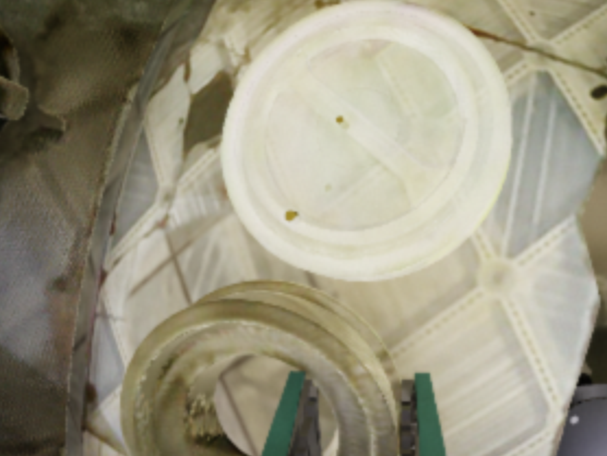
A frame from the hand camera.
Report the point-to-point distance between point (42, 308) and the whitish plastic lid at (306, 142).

151 mm

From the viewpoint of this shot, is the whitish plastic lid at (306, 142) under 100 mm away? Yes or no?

no

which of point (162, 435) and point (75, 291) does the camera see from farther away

point (75, 291)

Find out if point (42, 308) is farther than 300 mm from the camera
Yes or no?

no

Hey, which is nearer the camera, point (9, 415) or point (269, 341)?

point (269, 341)

